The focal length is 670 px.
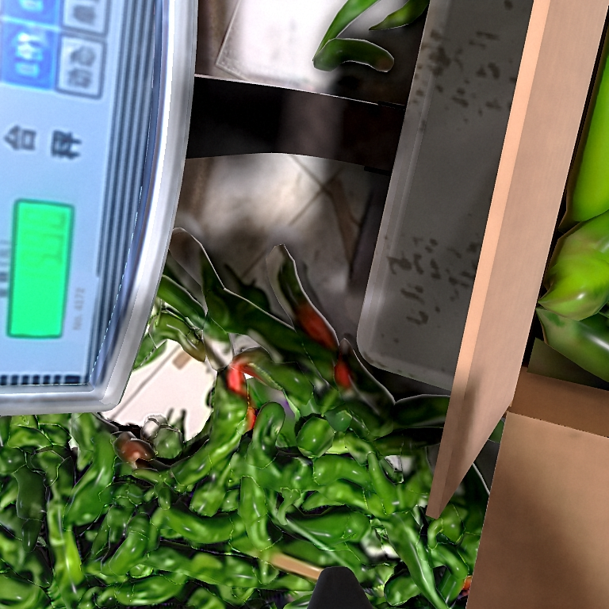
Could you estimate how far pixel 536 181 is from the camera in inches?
6.43

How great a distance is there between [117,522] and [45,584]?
0.096m

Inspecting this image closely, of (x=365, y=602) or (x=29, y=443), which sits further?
(x=29, y=443)

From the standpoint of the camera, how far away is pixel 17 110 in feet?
0.769

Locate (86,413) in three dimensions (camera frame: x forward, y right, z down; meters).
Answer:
(0.684, -0.223, 0.111)

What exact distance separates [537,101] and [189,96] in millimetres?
151

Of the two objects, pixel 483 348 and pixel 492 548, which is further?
pixel 492 548

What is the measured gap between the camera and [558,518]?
0.656 ft

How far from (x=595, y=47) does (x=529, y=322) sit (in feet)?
0.279

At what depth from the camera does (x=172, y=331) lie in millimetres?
619

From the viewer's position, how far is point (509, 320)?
0.182 m

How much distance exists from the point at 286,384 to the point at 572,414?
353 millimetres

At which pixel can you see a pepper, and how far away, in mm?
(193,263), 591 mm

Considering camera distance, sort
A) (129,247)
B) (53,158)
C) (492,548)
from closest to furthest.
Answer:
(492,548)
(53,158)
(129,247)

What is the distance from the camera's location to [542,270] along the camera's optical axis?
0.714 feet

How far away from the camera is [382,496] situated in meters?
0.567

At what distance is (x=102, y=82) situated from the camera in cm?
24.1

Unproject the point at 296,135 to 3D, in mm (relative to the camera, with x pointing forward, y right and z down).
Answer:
(471, -5, -118)
